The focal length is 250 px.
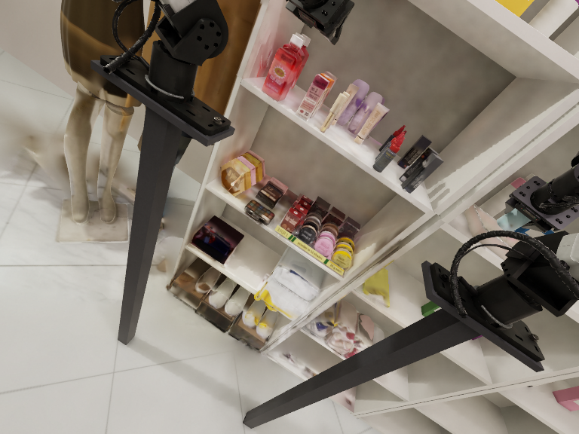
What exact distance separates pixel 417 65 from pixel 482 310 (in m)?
0.717

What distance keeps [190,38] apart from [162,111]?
0.356ft

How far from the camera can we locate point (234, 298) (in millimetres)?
1223

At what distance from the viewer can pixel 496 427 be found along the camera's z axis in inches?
46.62

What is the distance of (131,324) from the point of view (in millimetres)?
902

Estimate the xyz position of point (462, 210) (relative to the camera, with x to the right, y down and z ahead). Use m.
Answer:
(0.430, -0.016, 0.614)

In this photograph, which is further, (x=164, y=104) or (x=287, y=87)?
(x=287, y=87)

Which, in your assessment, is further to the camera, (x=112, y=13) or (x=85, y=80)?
(x=85, y=80)

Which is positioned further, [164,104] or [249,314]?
[249,314]

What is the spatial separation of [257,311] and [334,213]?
0.634 meters

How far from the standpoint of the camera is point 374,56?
776mm

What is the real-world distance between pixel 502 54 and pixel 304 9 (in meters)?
0.519

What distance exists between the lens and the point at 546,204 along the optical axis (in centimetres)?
42.6

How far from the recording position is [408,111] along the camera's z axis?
0.820 metres

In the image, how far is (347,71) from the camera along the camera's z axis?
0.819 metres

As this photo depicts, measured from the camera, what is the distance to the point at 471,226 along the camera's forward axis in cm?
69.9

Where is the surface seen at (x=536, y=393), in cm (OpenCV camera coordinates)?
(94.0, 67.3, 94.0)
